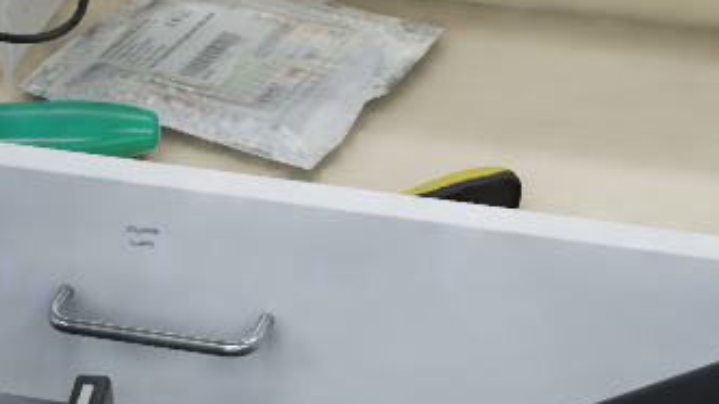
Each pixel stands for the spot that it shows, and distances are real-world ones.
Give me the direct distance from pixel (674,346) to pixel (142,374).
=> 1 ft
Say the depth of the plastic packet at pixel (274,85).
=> 6 ft
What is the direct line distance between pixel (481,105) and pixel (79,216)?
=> 1 ft
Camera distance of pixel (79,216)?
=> 5 ft
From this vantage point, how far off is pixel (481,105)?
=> 6 ft
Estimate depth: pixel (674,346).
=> 5 ft
